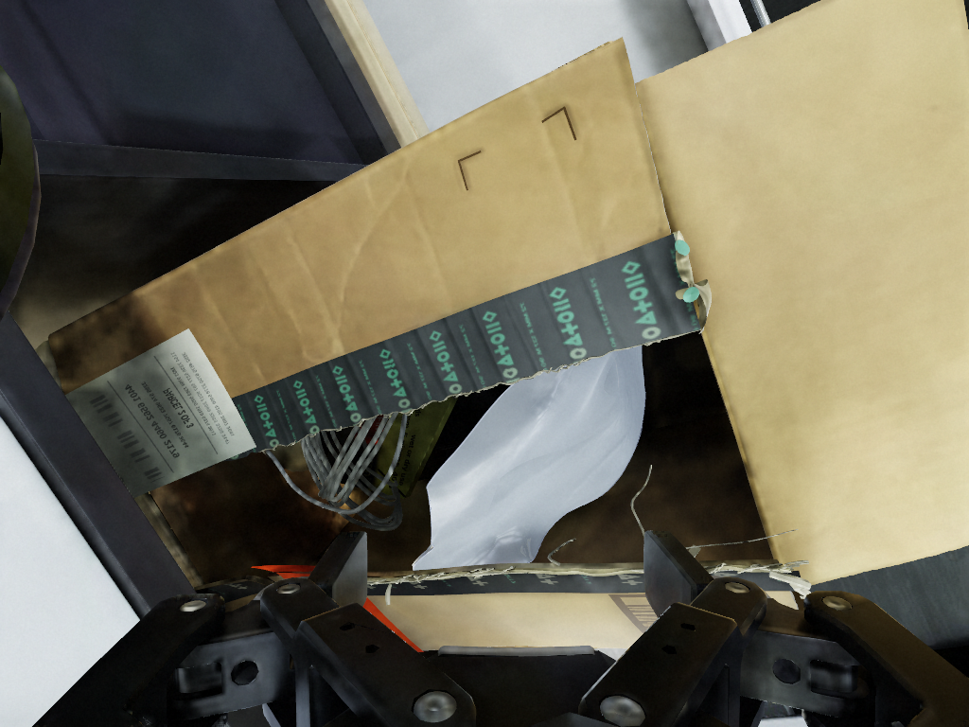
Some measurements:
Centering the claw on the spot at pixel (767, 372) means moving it 0.107 m right and 0.056 m up.
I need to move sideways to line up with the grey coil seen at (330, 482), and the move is 0.112 m left.
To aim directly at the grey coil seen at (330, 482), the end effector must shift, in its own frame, down.
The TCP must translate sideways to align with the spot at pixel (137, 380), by 0.223 m left.
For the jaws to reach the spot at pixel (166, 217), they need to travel 0.190 m left, 0.140 m up and 0.132 m forward.
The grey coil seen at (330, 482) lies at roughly 0.356 m from the camera.
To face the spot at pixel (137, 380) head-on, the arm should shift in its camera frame up.
